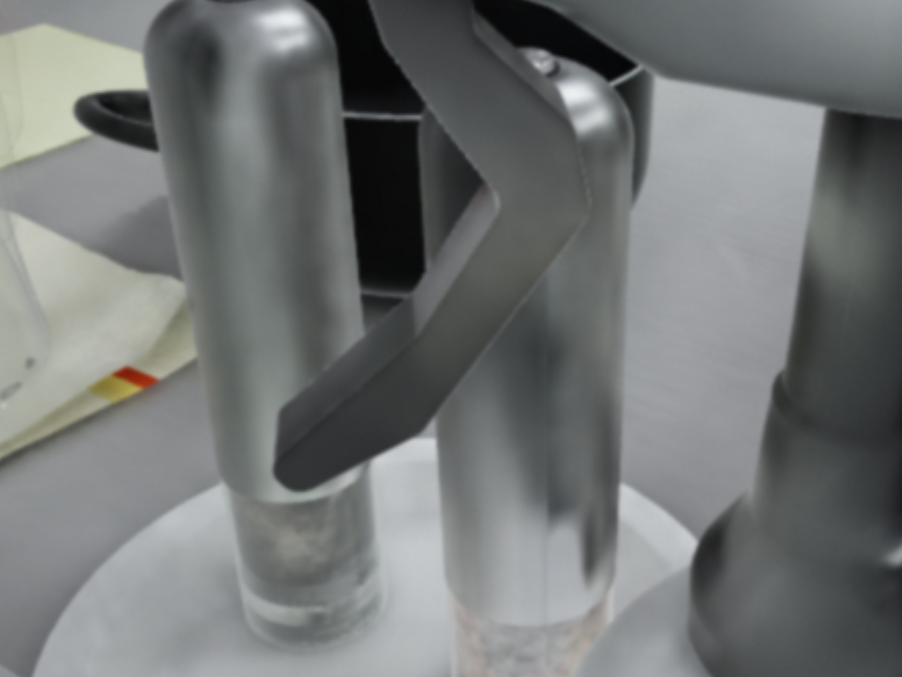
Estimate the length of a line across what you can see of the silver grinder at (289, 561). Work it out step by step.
Physical size ≈ 4.8 cm
Endpoints: (237, 569), (382, 549)
Size in pixels = √((382 - 237)² + (569 - 549)²) = 146 px
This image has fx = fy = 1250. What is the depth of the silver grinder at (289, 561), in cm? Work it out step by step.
Distance from the camera = focal length × physical size / size in pixels = 1250 × 4.8 / 146 = 41.1 cm
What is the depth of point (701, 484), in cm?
50.8
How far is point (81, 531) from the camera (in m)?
0.475
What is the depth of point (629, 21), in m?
0.135
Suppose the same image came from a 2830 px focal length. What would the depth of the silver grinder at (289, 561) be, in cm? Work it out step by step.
Distance from the camera = focal length × physical size / size in pixels = 2830 × 4.8 / 146 = 93.0 cm
